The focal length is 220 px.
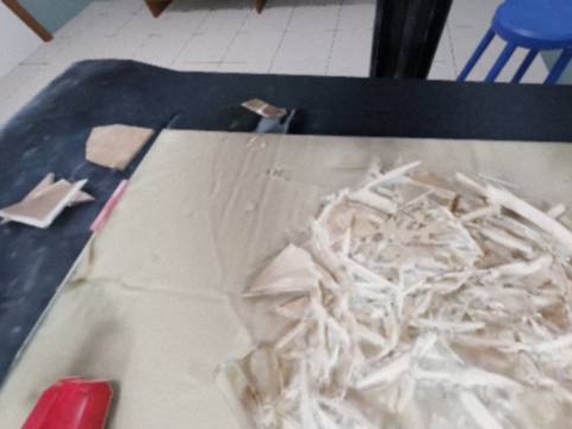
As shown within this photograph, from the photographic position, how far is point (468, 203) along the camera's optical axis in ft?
0.345

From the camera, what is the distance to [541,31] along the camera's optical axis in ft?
1.817

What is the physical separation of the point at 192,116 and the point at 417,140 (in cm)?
18.1

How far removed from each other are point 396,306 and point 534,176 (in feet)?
0.374

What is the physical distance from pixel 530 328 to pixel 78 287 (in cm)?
22.7

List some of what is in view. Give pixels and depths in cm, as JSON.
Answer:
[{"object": "wood chip", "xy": [297, 306], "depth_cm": 10.6}, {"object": "small wood scrap", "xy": [113, 142], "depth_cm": 20.5}]

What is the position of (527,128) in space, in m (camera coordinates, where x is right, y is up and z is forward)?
(0.164, 0.058, 0.121)

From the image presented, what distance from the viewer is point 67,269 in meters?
0.161

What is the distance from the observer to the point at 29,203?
7.12 inches

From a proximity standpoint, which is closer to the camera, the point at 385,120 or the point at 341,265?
the point at 341,265

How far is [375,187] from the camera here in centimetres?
12.2

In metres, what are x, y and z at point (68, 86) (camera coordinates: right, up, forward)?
(-0.211, 0.130, 0.271)

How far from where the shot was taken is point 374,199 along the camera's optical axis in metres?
0.117

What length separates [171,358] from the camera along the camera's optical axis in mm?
116

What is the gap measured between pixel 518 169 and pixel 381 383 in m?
0.139

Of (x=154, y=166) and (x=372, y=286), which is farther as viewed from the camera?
(x=154, y=166)

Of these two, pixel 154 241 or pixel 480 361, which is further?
pixel 154 241

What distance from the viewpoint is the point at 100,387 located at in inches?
4.32
